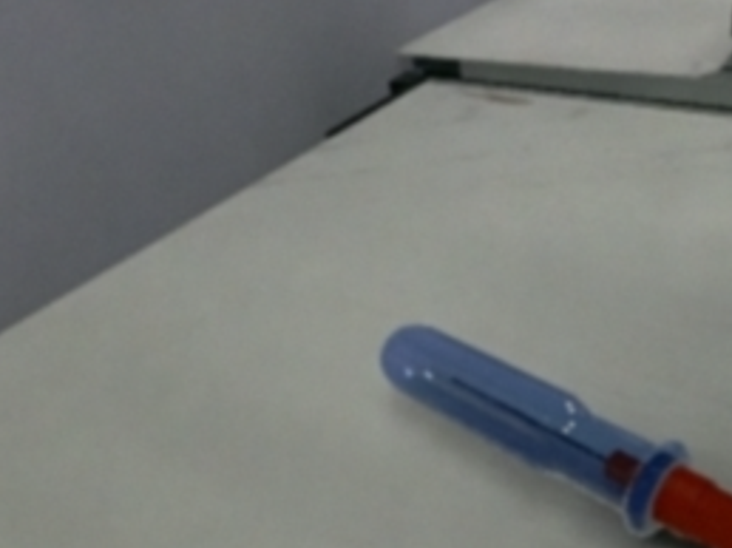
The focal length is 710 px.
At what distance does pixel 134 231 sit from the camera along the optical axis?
353mm

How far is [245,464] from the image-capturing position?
18.4 centimetres

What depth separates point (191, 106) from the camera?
363 millimetres

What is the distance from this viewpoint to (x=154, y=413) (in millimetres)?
210

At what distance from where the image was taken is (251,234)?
0.292m

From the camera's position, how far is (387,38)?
17.75 inches

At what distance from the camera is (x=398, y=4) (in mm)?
452

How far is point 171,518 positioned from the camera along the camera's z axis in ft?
0.571

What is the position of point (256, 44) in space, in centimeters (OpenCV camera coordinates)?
(-4.8, -10.9, 38.3)

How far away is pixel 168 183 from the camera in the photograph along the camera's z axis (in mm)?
361
